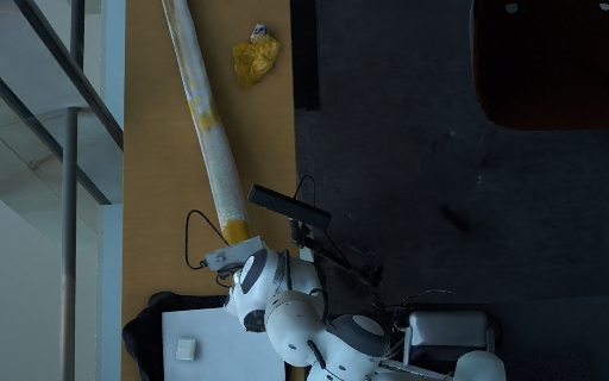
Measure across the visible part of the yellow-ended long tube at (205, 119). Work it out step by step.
True size ≈ 6.9 cm
Edge pixels: (193, 123), (219, 116)
Size in pixels = √((219 − 193)² + (123 − 116)²) = 27 px
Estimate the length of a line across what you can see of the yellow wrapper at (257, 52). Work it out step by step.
True size ≈ 14.0 cm
Edge pixels: (236, 73), (273, 38)
Size in pixels = √((273 − 236)² + (73 − 38)²) = 51 px
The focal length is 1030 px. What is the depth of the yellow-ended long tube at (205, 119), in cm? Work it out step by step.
Depth = focal length × true size / size in pixels = 1030 × 6.9 / 27 = 263.2 cm
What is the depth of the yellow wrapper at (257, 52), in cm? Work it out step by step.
Depth = focal length × true size / size in pixels = 1030 × 14.0 / 51 = 282.7 cm
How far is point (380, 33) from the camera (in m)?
3.609
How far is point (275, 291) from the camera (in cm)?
226.9
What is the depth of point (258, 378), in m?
2.536
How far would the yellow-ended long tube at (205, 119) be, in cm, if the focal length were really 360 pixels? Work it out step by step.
Depth = focal length × true size / size in pixels = 360 × 6.9 / 27 = 92.0 cm
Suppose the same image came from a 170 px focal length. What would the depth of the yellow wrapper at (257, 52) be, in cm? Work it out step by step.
Depth = focal length × true size / size in pixels = 170 × 14.0 / 51 = 46.7 cm
